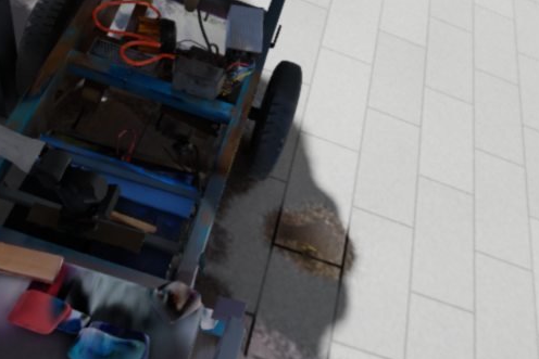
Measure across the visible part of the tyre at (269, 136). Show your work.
Physical size ≈ 46.1 cm
Opposite edges: (256, 180), (292, 62)
Size in the image = √((292 - 256)² + (180 - 62)²) = 123 px
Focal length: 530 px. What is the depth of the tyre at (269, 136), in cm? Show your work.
Distance from the camera = focal length · physical size / size in the image = 530 · 46.1 / 123 = 198.6 cm
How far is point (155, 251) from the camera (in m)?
1.525
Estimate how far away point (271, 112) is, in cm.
186.5
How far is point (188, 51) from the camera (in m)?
2.124
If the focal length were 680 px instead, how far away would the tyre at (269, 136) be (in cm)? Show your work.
Distance from the camera = focal length · physical size / size in the image = 680 · 46.1 / 123 = 254.9 cm
